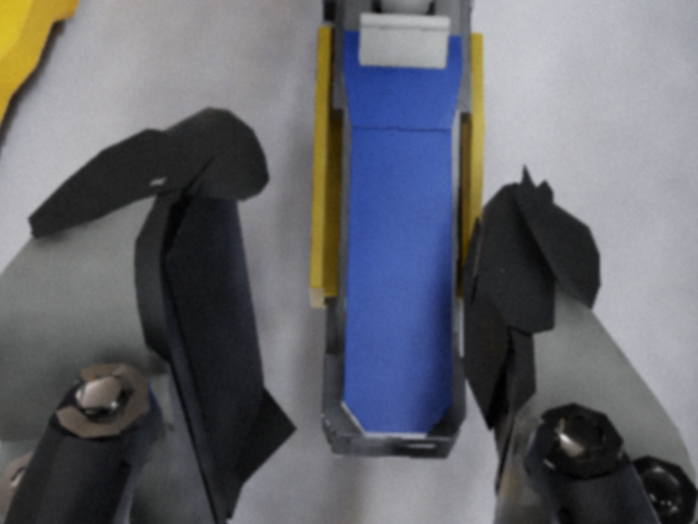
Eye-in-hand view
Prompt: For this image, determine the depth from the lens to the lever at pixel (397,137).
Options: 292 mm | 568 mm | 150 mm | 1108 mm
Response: 150 mm

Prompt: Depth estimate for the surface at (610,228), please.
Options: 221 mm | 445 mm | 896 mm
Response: 221 mm

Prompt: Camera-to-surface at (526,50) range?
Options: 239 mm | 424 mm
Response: 239 mm

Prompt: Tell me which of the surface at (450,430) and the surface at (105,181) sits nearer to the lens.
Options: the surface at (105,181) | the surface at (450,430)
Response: the surface at (105,181)

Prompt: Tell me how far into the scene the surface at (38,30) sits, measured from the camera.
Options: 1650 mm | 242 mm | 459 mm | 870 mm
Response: 242 mm

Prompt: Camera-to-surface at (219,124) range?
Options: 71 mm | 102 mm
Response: 102 mm

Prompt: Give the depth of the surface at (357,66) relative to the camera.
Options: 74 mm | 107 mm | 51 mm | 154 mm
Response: 154 mm

